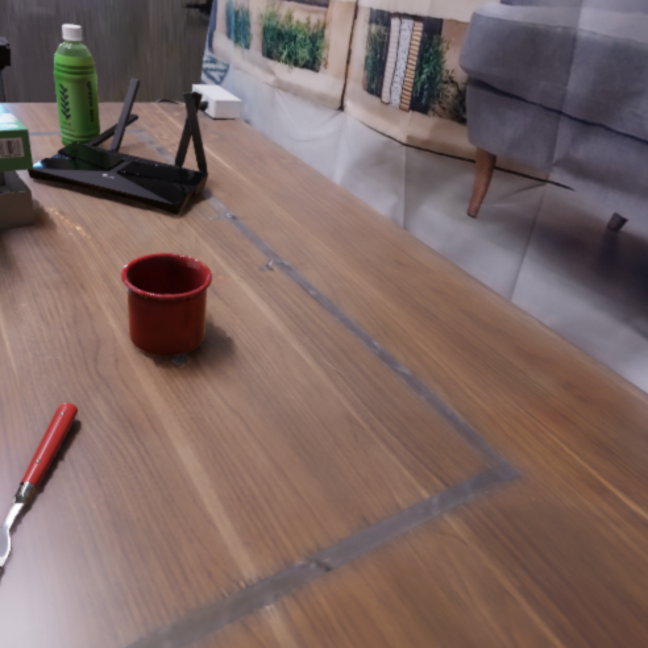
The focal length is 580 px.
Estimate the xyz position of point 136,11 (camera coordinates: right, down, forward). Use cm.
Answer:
(-77.6, -129.0, 236.0)

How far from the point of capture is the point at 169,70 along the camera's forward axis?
100.69 inches

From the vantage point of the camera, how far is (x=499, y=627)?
421 mm

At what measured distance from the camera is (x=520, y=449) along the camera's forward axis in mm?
579

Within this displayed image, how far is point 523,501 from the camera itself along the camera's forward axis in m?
0.524

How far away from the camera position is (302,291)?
0.768 meters

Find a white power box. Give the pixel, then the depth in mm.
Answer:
(215, 95), 1370 mm

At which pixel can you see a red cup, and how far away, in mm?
(161, 316), 583 mm

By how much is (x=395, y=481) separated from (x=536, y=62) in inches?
20.98

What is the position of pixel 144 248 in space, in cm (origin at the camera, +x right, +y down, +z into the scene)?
(-25.2, -10.6, 80.3)

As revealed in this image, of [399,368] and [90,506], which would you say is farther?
[399,368]

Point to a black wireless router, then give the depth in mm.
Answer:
(149, 185), 918 mm

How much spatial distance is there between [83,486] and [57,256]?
0.394m

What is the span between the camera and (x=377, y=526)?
477 millimetres

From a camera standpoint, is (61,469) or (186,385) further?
(186,385)

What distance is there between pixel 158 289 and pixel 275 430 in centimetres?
22.3

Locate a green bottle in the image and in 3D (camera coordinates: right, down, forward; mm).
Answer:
(86, 120), at (-432, -370, 1039)

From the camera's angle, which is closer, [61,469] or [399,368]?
[61,469]

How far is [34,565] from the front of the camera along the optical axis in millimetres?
405

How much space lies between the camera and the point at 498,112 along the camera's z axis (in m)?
0.775

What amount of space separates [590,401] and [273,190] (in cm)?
64.3
